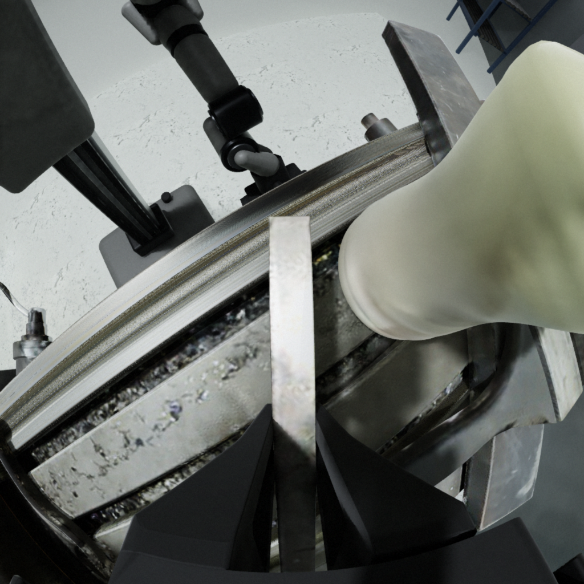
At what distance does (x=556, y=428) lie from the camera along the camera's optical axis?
933 mm

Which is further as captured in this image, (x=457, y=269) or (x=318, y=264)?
(x=318, y=264)

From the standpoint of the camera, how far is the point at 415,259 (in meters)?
0.09

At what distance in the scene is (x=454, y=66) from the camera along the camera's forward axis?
182 mm

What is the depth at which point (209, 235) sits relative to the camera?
0.15 meters

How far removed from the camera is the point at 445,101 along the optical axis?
0.17 metres

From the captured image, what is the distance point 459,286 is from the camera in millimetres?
79

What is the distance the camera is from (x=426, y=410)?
17.7 cm

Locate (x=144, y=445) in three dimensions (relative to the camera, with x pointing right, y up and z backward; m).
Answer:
(-0.084, -0.087, -0.132)

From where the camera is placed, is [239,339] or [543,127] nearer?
[543,127]

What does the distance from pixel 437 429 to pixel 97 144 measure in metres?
0.68

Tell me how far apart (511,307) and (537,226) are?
31mm

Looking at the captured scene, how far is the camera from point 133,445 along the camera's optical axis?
0.13 metres

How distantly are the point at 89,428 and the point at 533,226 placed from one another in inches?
9.02

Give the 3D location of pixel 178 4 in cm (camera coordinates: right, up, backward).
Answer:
(-17.8, 44.9, -26.1)

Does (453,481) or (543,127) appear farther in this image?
(453,481)

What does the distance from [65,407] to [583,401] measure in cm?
181.0
